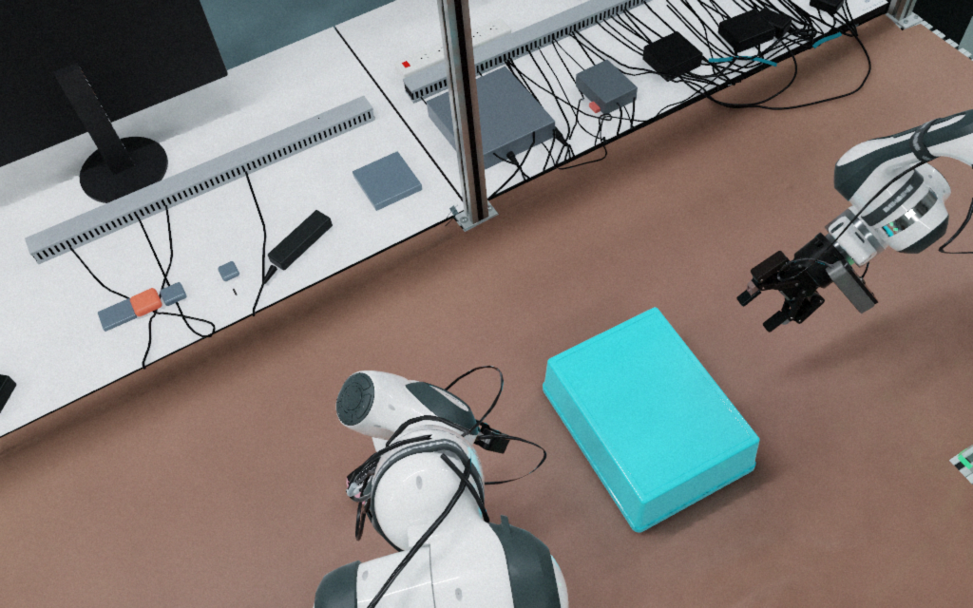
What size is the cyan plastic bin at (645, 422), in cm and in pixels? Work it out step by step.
Real size ~ 32.9 cm
Edges: (599, 334), (704, 497)
Size in the image = sqrt((704 - 599)**2 + (497 - 334)**2) = 194 px
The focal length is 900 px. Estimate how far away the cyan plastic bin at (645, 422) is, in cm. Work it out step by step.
Depth = focal length * real size / size in the image = 900 * 32.9 / 194 = 152.6 cm
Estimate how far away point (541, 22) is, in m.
2.206
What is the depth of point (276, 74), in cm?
221.6
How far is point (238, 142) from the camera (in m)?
2.088
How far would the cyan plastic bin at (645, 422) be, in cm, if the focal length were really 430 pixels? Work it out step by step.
Depth = focal length * real size / size in the image = 430 * 32.9 / 194 = 72.9 cm
